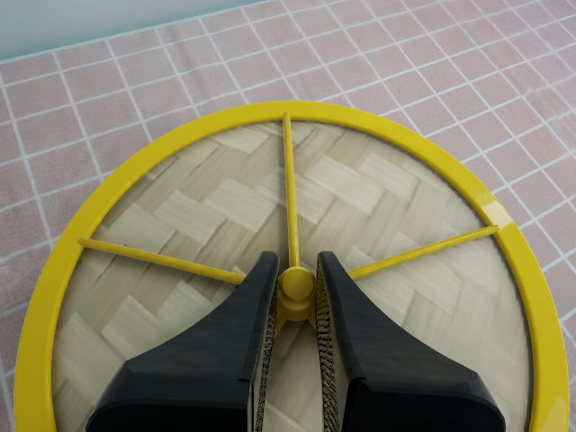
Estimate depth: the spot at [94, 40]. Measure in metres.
0.334 metres, roughly.
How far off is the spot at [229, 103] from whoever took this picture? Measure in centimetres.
Its depth is about 32.6 centimetres.
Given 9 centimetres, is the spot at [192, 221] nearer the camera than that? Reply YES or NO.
NO
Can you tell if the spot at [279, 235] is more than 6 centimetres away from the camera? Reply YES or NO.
YES
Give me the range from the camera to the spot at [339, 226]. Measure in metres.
0.145 metres from the camera.
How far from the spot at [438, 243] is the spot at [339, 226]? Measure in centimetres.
approx 4.2 centimetres
